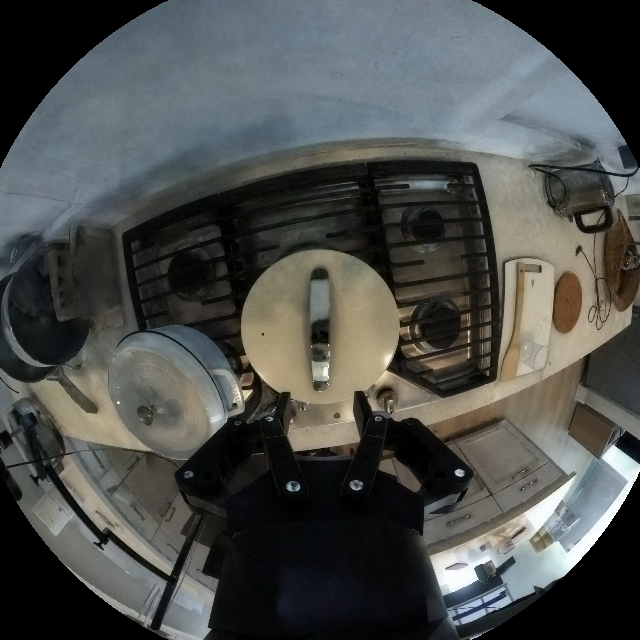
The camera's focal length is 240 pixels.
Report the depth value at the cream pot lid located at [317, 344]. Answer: Its depth is about 270mm.
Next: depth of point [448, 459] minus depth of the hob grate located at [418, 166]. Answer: -265mm, approximately.
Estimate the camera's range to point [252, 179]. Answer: It's 407mm away.
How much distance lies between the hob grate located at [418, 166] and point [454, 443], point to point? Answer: Around 1830mm.
